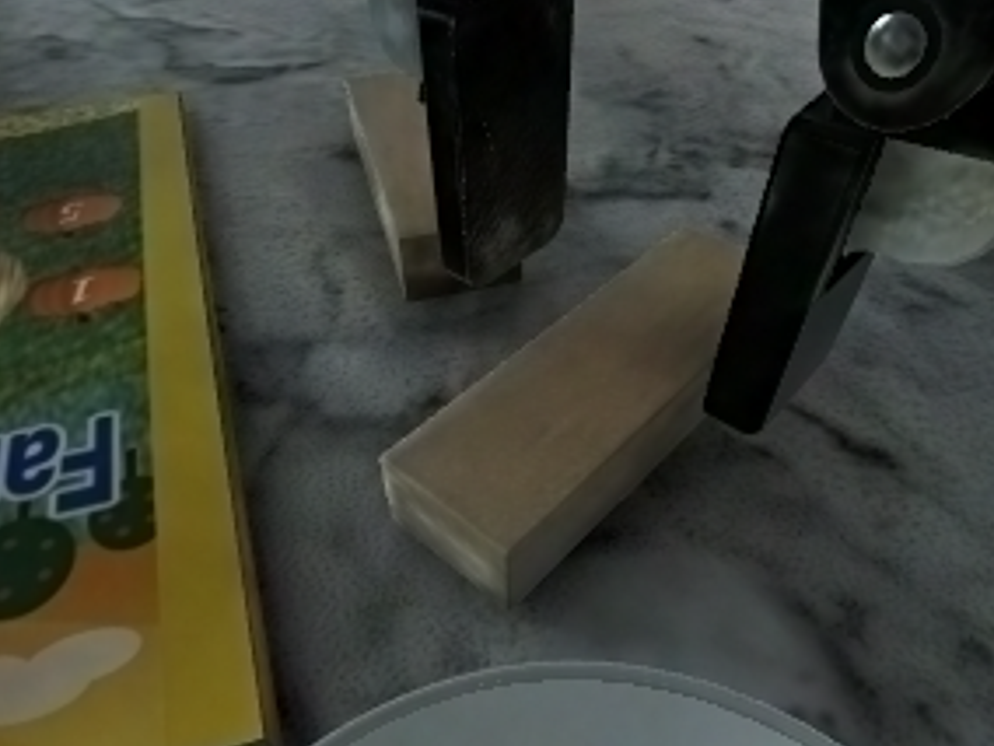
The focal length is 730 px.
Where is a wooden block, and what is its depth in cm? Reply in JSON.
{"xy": [551, 457], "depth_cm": 9.9}
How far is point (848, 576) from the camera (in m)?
0.10
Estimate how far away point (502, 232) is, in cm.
10.7
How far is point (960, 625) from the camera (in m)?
0.10
